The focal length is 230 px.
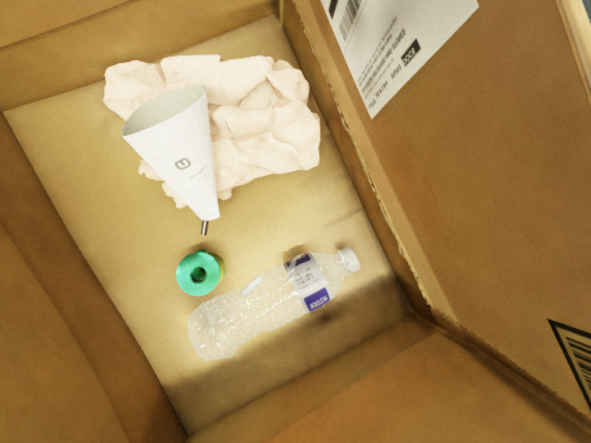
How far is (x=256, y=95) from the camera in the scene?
0.285m

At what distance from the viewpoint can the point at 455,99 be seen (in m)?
0.117

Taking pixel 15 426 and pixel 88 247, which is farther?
pixel 88 247

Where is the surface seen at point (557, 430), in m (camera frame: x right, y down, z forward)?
(0.169, 0.134, 0.137)

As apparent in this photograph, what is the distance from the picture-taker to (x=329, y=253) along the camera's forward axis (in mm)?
318

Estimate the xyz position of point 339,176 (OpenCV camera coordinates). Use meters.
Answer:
(0.064, -0.062, 0.317)

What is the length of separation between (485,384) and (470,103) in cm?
21.8

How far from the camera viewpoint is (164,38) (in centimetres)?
28.4

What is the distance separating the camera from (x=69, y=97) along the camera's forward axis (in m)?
0.303

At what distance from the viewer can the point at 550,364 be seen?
0.136 m

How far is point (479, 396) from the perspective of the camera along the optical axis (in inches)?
6.91

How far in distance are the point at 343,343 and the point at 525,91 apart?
327 millimetres

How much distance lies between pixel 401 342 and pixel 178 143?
0.323 m

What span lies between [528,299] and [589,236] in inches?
2.37

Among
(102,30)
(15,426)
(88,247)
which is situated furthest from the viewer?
(88,247)

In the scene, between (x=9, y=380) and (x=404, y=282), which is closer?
(x=9, y=380)

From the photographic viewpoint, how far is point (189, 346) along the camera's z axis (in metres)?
0.321
